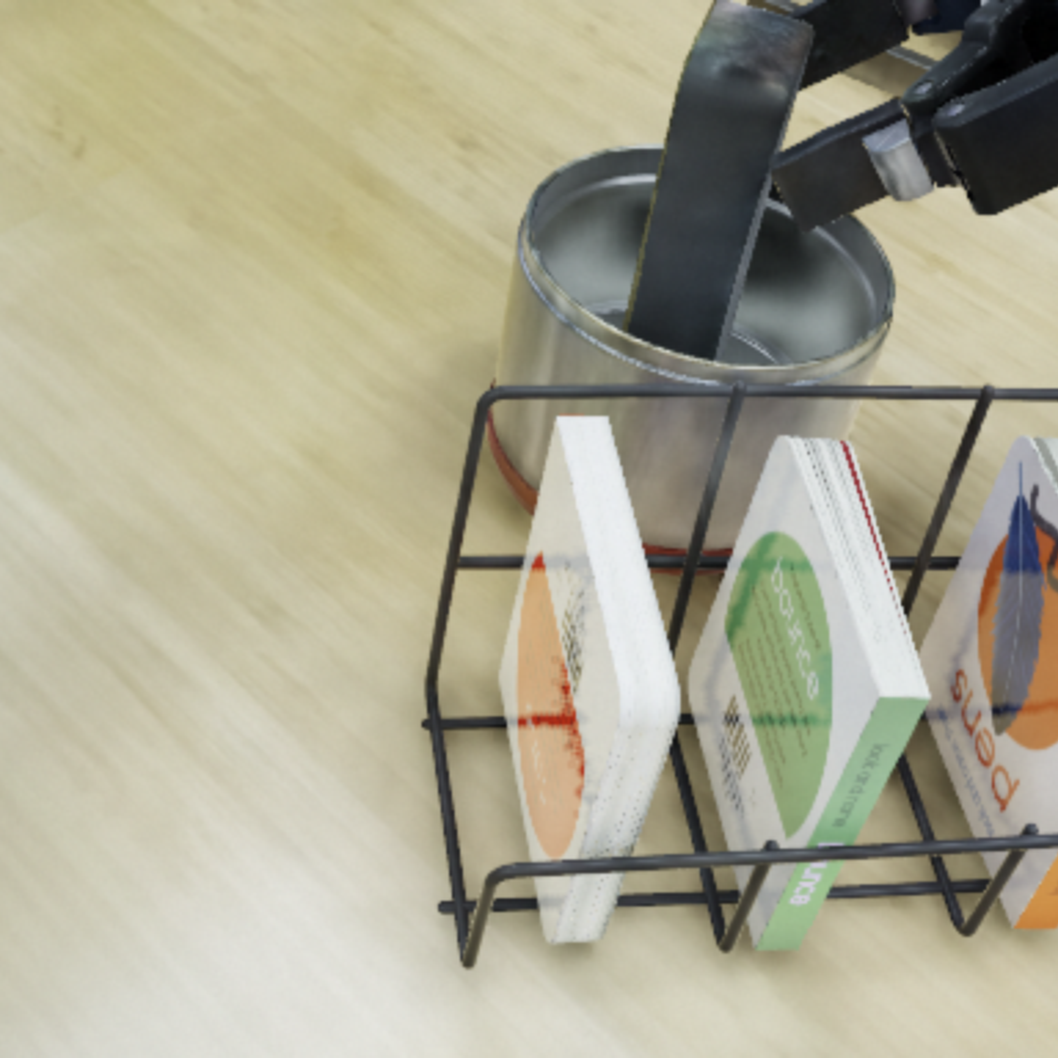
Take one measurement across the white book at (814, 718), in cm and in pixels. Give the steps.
Physical size ≈ 9.4 cm
Opposite edges: (754, 492), (848, 845)
Size in pixels = sqrt((848 - 754)^2 + (845 - 492)^2) = 365 px
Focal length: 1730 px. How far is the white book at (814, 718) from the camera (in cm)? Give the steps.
Depth = focal length * physical size / size in pixels = 1730 * 9.4 / 365 = 44.6 cm
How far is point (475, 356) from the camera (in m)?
0.60
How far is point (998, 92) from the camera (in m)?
0.40
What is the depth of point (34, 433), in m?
0.53
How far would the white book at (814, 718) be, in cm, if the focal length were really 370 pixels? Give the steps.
Depth = focal length * physical size / size in pixels = 370 * 9.4 / 365 = 9.5 cm
